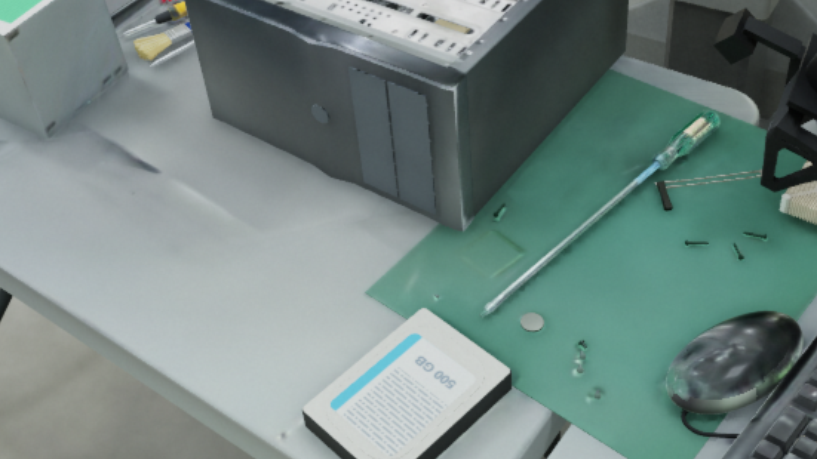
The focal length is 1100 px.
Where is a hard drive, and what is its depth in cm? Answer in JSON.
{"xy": [427, 362], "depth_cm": 91.6}
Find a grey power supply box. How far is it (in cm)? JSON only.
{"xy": [39, 11], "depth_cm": 120.8}
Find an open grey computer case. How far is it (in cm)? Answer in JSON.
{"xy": [264, 65], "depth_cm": 111.7}
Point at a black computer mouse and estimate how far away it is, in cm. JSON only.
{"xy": [752, 354], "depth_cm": 86.5}
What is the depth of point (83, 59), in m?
1.280
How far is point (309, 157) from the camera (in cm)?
115.8
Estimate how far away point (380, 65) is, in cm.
99.1
